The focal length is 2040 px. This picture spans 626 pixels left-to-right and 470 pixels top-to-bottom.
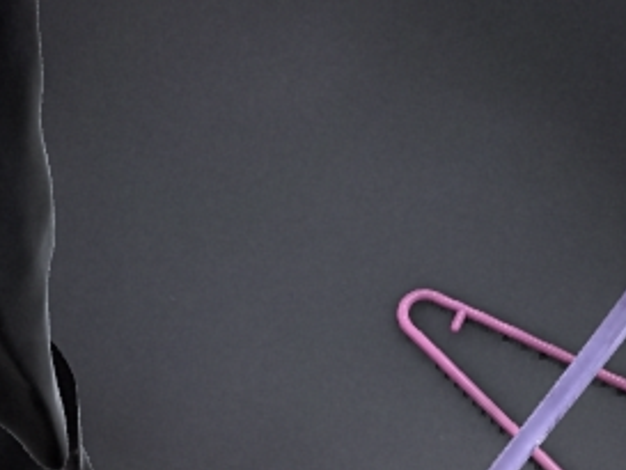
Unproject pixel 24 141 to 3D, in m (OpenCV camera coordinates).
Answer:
(-0.140, -0.046, 0.986)

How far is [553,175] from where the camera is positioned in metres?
1.42

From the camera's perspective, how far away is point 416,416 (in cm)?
132.5

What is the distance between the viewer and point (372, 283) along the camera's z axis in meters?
1.36

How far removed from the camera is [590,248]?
1.40 meters

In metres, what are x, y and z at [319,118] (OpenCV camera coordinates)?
(0.004, -0.080, 1.418)

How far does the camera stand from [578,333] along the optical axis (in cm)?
137.0

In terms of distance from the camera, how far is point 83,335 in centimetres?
131.5

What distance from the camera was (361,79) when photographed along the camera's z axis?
1.44m

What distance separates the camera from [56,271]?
4.373 ft

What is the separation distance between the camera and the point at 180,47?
4.684 ft

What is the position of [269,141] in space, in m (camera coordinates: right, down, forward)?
(-0.030, -0.064, 1.403)
